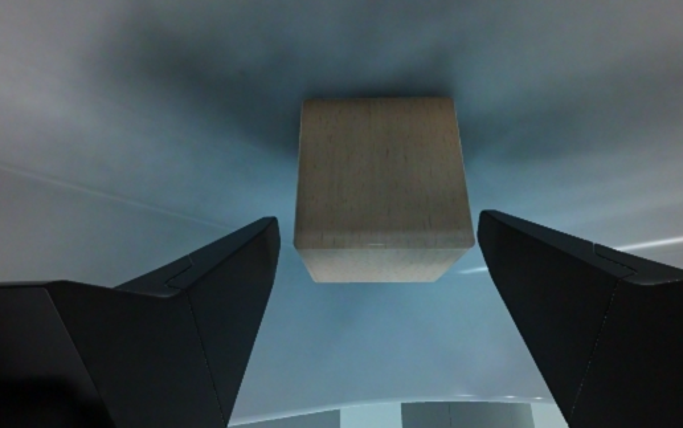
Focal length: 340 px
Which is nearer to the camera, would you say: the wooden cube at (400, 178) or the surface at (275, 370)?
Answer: Going with the wooden cube at (400, 178).
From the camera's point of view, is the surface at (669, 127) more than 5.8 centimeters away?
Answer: Yes.
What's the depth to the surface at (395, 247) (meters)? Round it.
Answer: About 0.08 meters from the camera.
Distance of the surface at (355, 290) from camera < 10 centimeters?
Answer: No.
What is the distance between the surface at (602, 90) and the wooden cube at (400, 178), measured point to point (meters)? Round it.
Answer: Somewhere around 0.07 meters.
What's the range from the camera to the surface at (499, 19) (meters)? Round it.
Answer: Somewhere near 0.08 meters.
